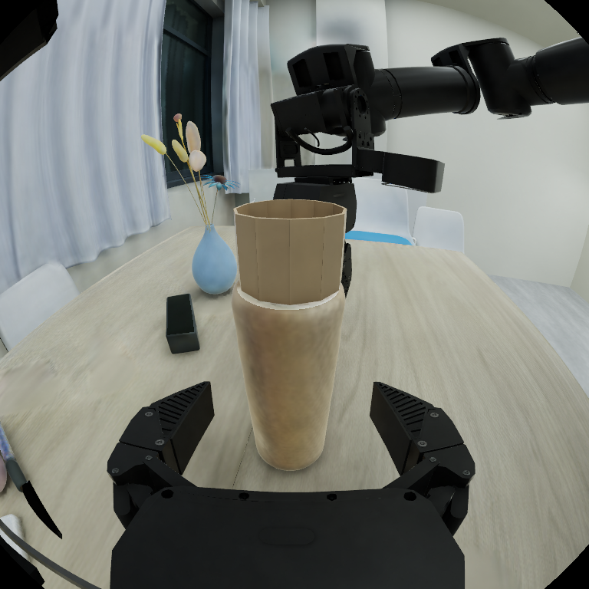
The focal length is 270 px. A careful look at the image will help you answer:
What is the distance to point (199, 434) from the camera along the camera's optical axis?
13.5cm

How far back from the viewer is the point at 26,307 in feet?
1.745

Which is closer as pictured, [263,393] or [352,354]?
[263,393]

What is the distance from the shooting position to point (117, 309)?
1.416ft

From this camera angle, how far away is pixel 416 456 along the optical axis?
9.3 cm

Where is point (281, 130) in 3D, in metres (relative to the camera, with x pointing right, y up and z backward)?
(-0.014, 0.176, -0.249)

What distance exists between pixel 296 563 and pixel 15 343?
0.911 meters

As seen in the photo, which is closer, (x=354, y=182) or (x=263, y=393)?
(x=263, y=393)

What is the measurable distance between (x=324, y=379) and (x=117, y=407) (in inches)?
10.10

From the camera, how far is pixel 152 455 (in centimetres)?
8.5

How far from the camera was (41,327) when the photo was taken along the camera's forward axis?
0.360 m

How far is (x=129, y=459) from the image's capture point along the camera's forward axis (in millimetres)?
80

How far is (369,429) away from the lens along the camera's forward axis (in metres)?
0.238

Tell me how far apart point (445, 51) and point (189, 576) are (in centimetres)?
53.3

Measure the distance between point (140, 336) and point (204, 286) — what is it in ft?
0.473

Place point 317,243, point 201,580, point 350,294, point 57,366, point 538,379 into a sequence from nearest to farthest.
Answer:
point 201,580
point 317,243
point 538,379
point 57,366
point 350,294

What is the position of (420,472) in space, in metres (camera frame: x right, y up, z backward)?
(0.048, -0.068, -0.078)
